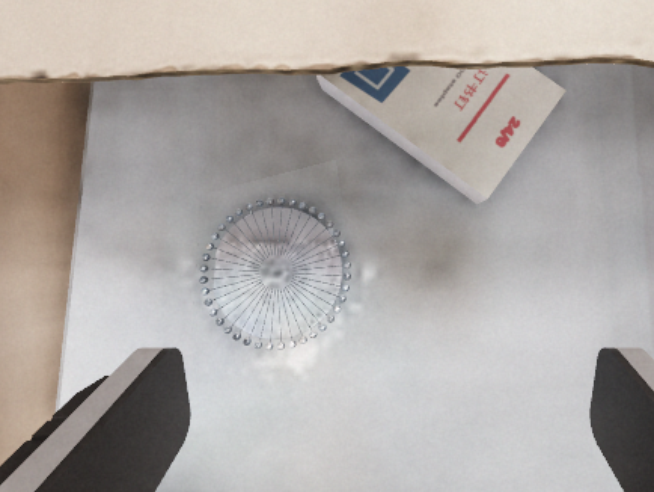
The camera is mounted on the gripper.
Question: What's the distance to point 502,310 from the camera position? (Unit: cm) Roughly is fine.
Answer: 22 cm

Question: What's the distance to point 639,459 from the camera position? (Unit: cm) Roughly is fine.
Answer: 7 cm

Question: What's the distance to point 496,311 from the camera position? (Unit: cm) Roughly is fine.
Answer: 22 cm

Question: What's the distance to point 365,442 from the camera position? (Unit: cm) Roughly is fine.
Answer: 21 cm

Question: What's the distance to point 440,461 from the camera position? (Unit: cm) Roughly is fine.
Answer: 20 cm

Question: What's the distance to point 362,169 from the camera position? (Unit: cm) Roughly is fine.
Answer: 23 cm

